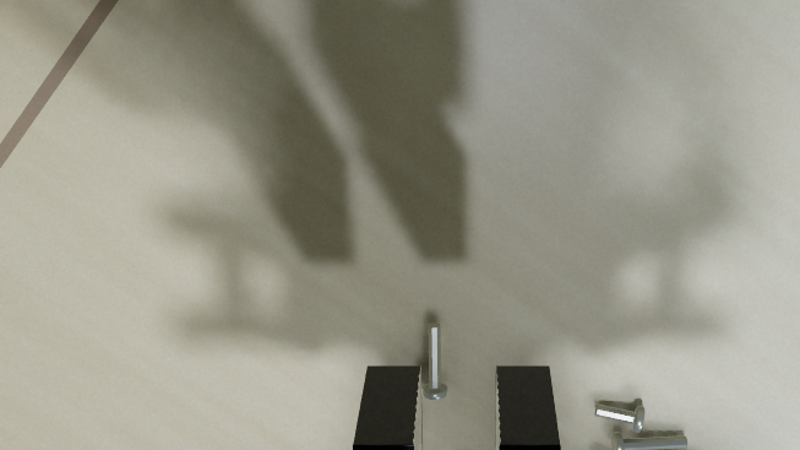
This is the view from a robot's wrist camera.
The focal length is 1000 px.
Need to know: does aligning with the point at (620, 433) require a leftward move of the jaws? Write 1 for yes and 0 for no. 0
In the wrist image, what vertical offset does the point at (620, 433) have from the end effector's pointing axis (cm)? No need to be exact. down by 2
Check the distance from my fingertips to the point at (441, 384). Measure in cm. No need to be exact. Digits only. 2
Looking down the gripper's axis, how far ahead of the tips is the point at (620, 433) (cm)? No need to be exact. Digits only. 2
